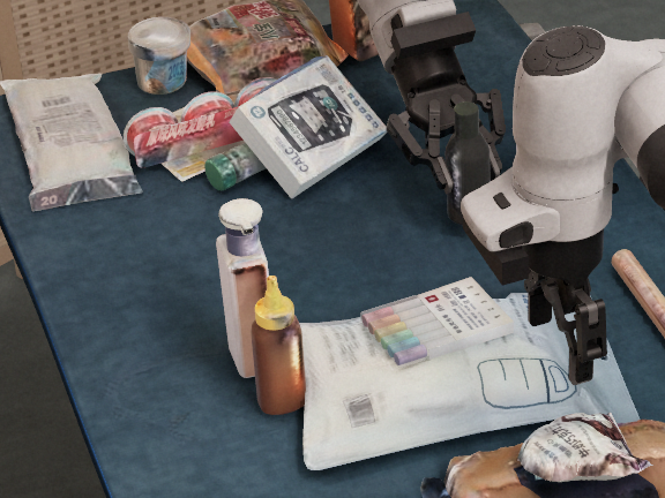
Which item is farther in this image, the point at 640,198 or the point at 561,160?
the point at 640,198

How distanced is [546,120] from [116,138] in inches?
36.38

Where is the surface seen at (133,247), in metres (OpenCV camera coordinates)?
(-0.228, -0.002, 2.546)

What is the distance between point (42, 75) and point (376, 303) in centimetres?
126.8

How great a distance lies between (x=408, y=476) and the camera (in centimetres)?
221.9

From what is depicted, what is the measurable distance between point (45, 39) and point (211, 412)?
134.5 centimetres

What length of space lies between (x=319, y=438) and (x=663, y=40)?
0.56 meters

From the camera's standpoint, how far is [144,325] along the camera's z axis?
7.979ft

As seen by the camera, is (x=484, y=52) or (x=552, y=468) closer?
(x=552, y=468)

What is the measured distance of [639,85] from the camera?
1.89 meters

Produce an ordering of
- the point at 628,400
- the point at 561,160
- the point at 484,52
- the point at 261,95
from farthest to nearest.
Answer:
the point at 484,52
the point at 261,95
the point at 628,400
the point at 561,160

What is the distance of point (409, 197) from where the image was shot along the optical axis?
8.506ft

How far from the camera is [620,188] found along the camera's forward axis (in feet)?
8.48

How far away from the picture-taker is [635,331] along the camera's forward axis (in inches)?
93.62

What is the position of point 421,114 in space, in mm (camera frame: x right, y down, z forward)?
(101, -151, 2503)

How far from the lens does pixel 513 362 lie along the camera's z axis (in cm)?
229.4

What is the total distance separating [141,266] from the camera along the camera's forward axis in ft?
8.25
